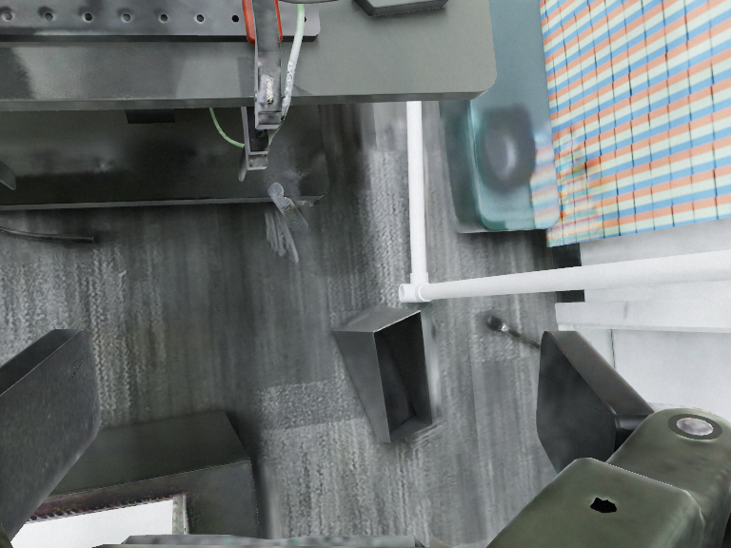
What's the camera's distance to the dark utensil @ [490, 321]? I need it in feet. 4.9
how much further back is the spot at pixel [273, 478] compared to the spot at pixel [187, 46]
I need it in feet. 2.9
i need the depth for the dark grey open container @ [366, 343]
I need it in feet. 3.9
